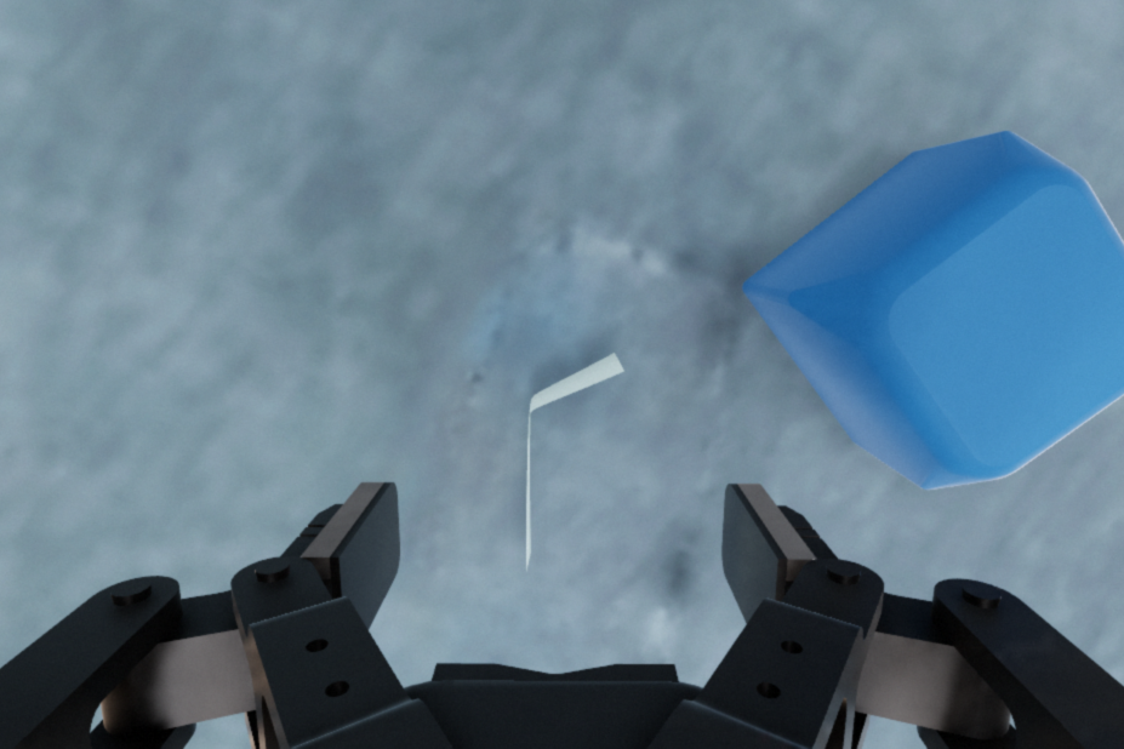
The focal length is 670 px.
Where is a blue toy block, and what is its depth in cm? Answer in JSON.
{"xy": [916, 358], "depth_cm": 13.7}
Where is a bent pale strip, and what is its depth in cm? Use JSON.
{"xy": [597, 376], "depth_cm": 18.3}
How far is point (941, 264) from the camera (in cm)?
13.3
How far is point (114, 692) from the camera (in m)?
0.095
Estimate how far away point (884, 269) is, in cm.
13.7
